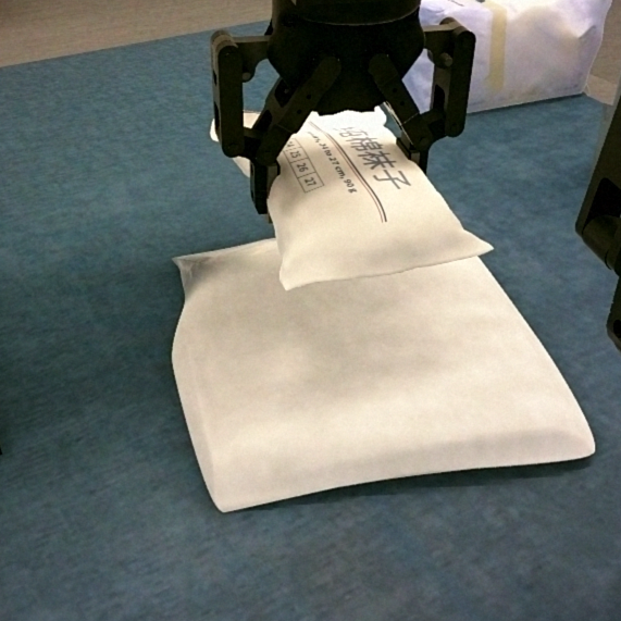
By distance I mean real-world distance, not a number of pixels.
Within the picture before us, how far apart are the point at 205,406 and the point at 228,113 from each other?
0.503 feet

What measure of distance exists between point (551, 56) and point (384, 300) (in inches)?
16.82

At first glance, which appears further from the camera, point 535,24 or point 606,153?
point 535,24

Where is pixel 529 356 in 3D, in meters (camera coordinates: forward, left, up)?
(0.473, -0.125, -0.026)

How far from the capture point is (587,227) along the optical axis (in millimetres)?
260

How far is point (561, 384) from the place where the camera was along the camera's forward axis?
18.55 inches

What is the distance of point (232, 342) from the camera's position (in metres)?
0.478

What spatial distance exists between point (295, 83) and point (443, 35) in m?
0.084

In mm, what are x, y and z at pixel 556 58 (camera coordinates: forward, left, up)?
(808, -240, 246)

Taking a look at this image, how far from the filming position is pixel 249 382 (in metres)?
0.450

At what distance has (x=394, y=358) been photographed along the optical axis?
1.515 ft

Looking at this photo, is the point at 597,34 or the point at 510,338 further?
the point at 597,34

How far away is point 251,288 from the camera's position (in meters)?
0.519

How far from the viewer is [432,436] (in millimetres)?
416

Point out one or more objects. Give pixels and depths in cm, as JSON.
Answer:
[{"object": "white printed bag", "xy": [361, 205], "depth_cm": 42.3}, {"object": "puffy white package", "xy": [372, 398], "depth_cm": 43.6}]

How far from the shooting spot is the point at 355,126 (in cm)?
51.1

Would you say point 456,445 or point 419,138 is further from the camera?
point 419,138

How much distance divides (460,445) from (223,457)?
120mm
